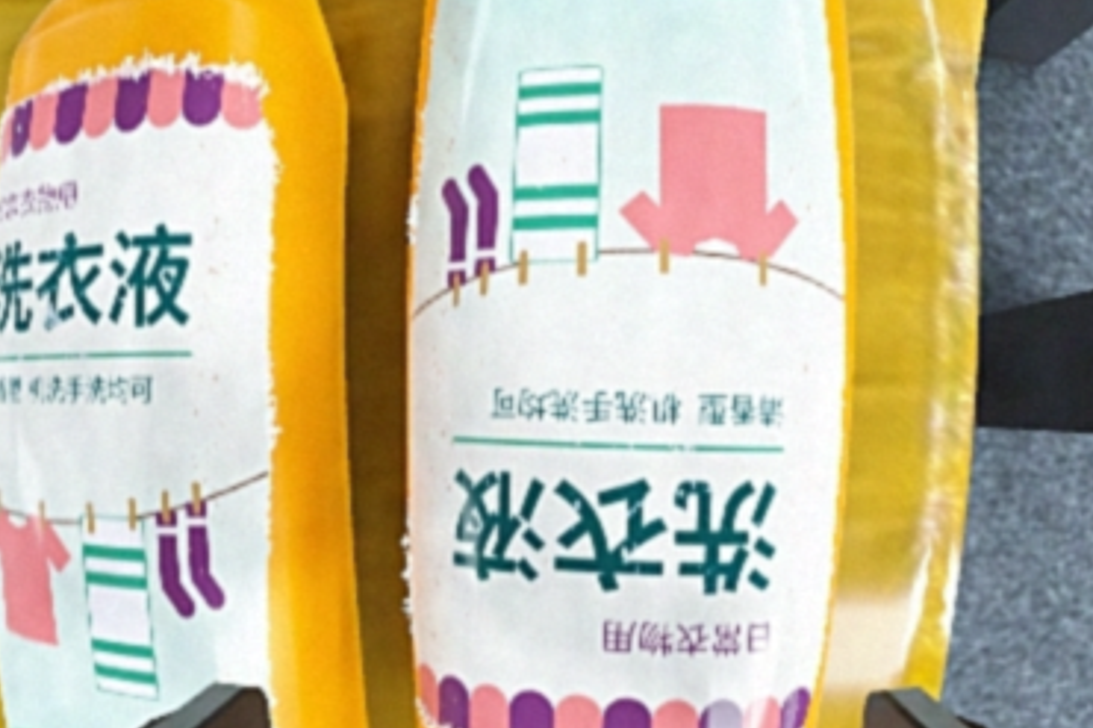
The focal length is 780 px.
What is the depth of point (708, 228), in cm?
12.0
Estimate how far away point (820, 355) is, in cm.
12.4
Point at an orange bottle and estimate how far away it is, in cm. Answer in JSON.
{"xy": [617, 204], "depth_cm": 12.1}
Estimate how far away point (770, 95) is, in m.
0.121
